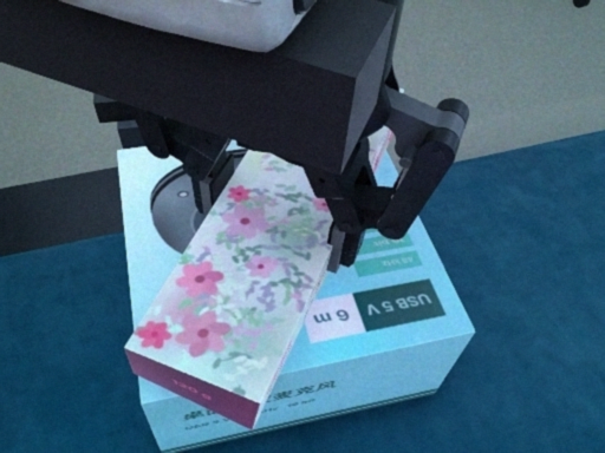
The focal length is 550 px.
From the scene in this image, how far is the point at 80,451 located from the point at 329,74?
305mm

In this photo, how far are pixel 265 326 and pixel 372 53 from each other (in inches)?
5.81

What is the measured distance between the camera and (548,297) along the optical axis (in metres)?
0.403

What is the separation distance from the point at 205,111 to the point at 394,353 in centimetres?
19.6

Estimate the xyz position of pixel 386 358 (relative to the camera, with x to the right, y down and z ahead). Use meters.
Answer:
(0.043, 0.067, 0.281)

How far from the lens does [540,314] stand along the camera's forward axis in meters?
0.394

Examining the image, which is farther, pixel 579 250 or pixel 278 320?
pixel 579 250

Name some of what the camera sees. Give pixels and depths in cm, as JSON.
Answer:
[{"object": "floral toothpaste box", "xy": [258, 253], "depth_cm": 24.9}]

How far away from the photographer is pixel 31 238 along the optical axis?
3.550 ft

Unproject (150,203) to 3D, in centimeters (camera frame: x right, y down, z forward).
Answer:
(-8.8, -1.3, 32.2)

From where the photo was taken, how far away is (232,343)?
0.730 ft

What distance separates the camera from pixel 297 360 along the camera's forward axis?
0.268 meters

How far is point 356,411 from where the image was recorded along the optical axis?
34.2 centimetres

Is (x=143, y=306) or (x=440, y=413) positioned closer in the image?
(x=143, y=306)

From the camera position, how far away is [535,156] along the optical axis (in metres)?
0.493

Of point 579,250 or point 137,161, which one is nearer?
point 137,161

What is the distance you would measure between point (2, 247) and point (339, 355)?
39.15 inches

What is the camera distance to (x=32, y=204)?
1133 millimetres
